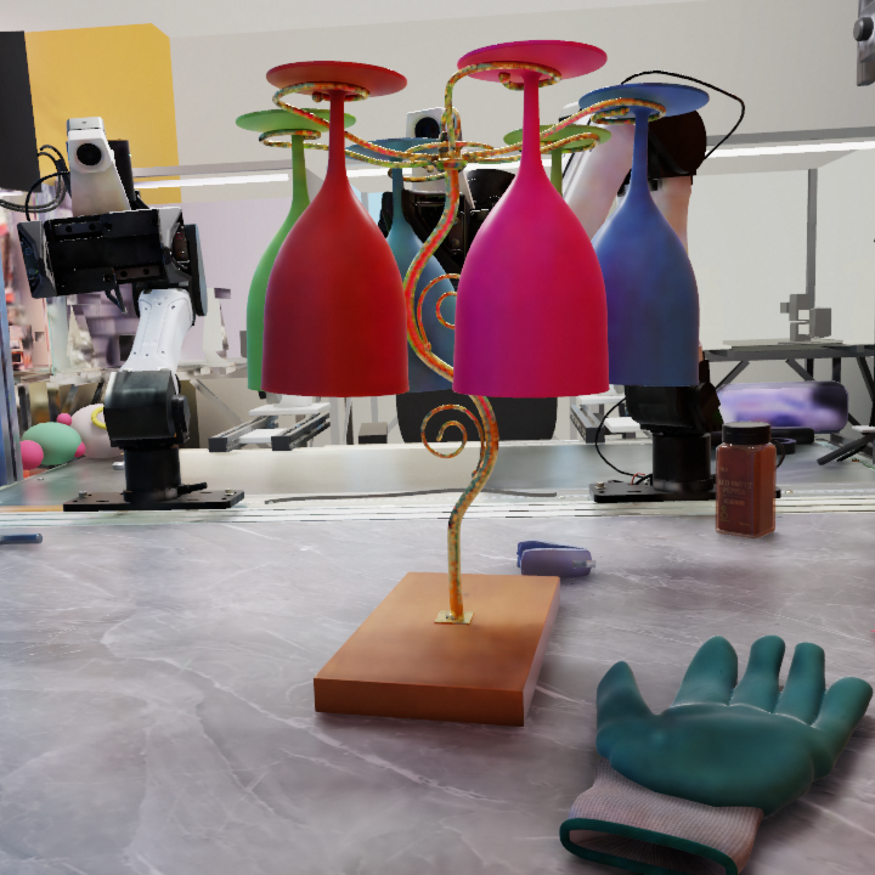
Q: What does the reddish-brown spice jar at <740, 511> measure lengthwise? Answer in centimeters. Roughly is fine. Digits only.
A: 9
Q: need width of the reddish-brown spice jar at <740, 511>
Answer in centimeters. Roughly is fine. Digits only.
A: 5
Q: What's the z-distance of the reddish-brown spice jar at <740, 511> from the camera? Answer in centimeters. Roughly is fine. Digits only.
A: 85
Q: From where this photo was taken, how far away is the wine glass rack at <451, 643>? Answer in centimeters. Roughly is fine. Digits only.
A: 55
